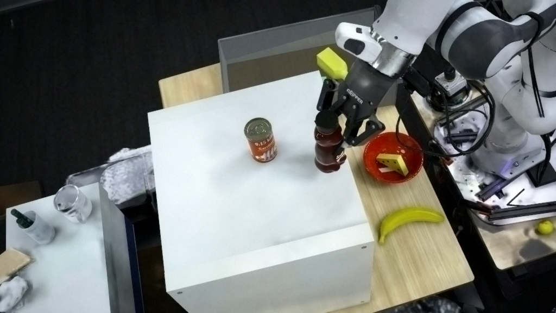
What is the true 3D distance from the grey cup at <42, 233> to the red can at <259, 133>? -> 87 centimeters.
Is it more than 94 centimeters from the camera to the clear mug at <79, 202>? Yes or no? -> Yes.
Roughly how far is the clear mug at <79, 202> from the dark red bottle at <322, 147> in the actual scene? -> 89 centimeters.
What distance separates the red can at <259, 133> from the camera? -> 103 centimeters.
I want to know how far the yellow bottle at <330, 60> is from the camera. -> 167 centimeters.
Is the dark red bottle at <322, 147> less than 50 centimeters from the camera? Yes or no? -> No.
